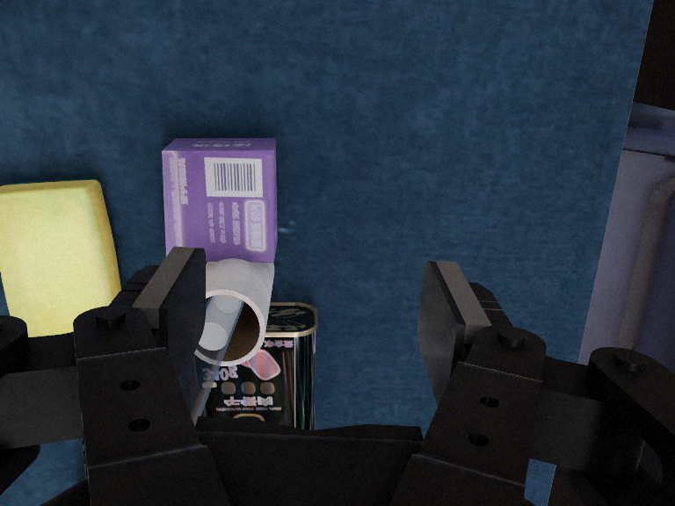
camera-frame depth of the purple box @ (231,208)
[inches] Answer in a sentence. Its depth is about 15.4 in.
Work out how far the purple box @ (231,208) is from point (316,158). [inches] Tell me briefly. Close to 2.9 in.
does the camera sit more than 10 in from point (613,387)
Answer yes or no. no
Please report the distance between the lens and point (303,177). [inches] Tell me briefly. Around 17.0 in.
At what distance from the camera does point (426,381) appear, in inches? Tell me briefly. 19.3 in.
